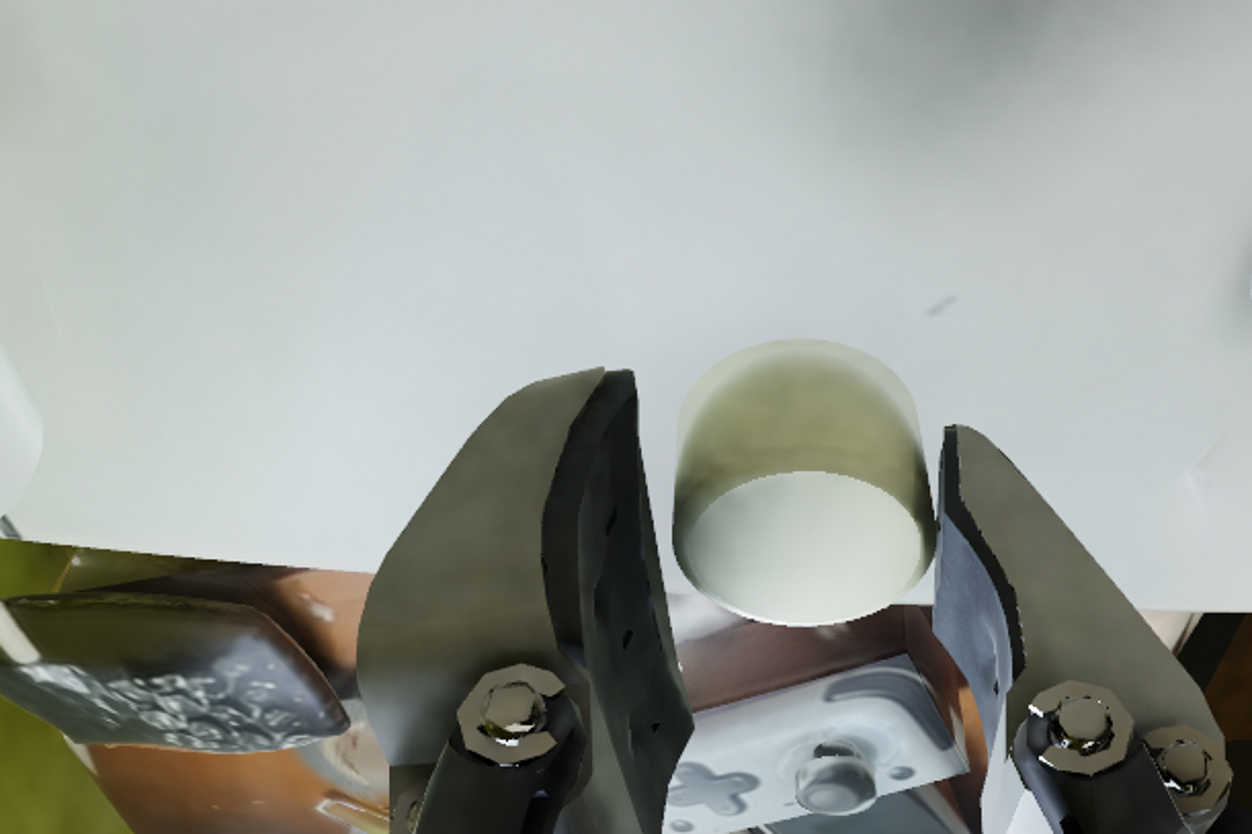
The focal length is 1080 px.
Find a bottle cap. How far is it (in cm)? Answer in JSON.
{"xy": [835, 484], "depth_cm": 11.4}
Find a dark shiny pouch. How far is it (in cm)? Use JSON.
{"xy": [197, 691], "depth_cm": 23.2}
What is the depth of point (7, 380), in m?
0.11
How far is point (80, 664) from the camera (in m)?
0.23
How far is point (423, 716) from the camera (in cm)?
8.7
